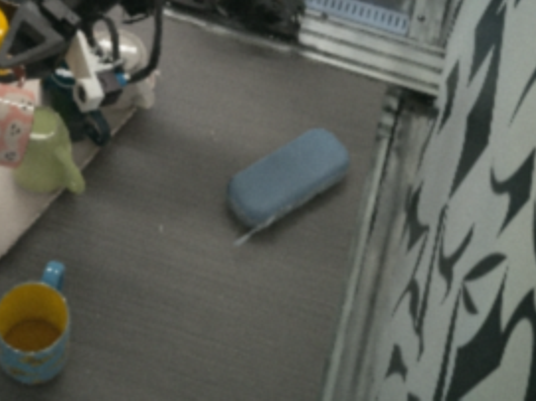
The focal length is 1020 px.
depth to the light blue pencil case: 1.4m
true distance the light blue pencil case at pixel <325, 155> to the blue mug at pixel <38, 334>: 0.4m
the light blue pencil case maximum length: 0.2m
